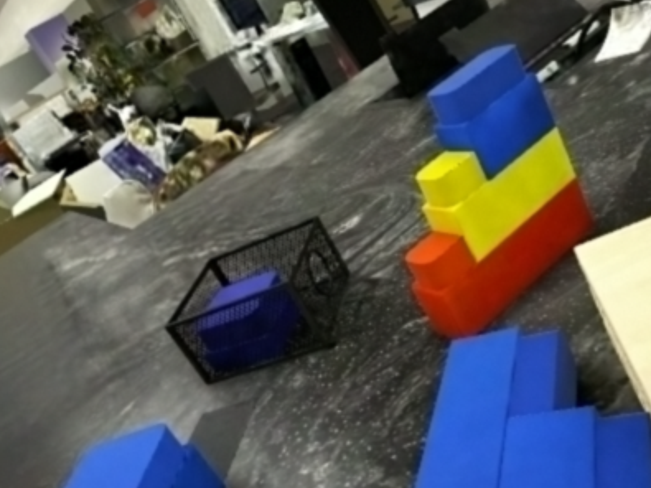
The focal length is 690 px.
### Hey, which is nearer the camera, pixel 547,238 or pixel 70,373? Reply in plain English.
Pixel 547,238.

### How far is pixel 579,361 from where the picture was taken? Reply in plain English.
That's 35.5 cm.

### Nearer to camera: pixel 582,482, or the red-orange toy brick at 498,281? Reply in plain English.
Pixel 582,482 is nearer the lens.

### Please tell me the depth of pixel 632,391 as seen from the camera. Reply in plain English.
About 32.0 cm.

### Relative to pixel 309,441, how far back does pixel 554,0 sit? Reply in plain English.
Roughly 46.7 cm farther from the camera.

